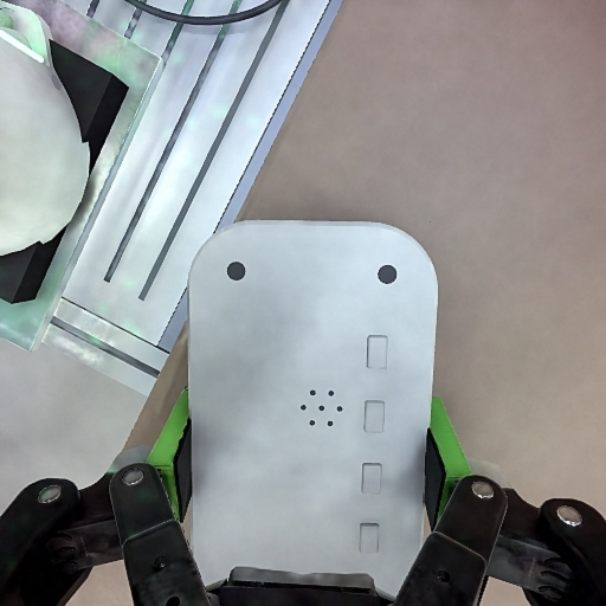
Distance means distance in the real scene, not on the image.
1. Between the spot at (354, 262) and the spot at (560, 420), what's the distance? A rough figure will do.
0.13 m.
2. The spot at (500, 320) and the spot at (323, 300): which is further from the camera?
The spot at (500, 320).
3. Estimate depth: the spot at (354, 262). A rough figure will do.
0.12 m.
4. i need the depth for the spot at (560, 420)
A rough figure will do.
0.18 m.
